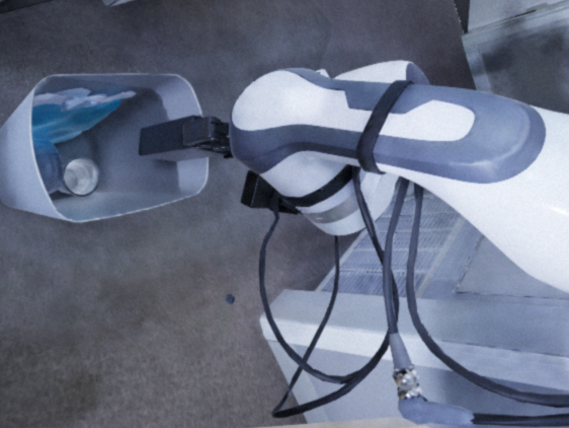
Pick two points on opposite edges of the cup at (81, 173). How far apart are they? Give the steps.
Actual span ≈ 7.4 cm
Edge pixels: (77, 196), (84, 157)
Span in the image = √((84 - 77)² + (196 - 157)²) = 40 px
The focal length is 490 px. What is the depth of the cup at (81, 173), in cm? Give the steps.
Distance from the camera = focal length · actual span / span in the image = 490 · 7.4 / 40 = 90.7 cm
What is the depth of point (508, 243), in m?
0.293
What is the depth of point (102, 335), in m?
0.952
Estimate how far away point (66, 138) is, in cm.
91.6
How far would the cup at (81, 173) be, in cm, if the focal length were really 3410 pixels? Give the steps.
Distance from the camera = focal length · actual span / span in the image = 3410 · 7.4 / 40 = 630.9 cm
